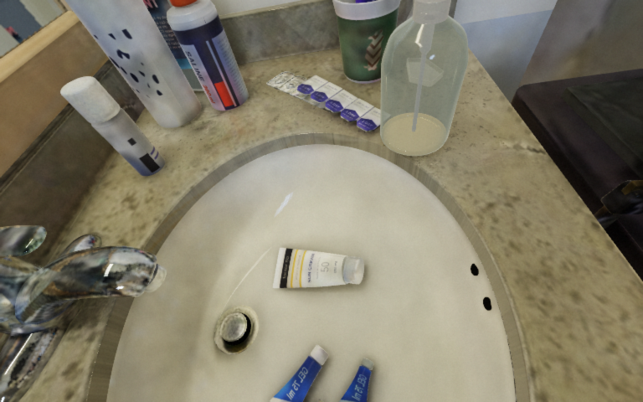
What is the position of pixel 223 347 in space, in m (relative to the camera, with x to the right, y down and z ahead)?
(-0.130, 0.195, 0.368)

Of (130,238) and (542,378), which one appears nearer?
(542,378)

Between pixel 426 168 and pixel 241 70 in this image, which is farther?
pixel 241 70

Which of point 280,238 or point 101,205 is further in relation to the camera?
point 280,238

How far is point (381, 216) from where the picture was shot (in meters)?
0.385

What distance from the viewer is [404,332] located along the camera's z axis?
0.316 metres

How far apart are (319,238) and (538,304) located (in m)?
0.274

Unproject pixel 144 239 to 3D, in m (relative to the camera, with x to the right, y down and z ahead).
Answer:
(-0.193, 0.042, 0.301)

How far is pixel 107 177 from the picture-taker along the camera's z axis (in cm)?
37.5

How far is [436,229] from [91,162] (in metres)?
0.447

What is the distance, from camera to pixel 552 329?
19.8cm

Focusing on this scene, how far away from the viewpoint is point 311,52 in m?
0.506

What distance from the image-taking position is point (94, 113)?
0.944 ft

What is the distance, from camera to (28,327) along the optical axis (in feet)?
0.751

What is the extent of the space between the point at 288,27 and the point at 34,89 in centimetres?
35.5

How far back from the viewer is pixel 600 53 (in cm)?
59.8

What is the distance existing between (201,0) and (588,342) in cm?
50.4
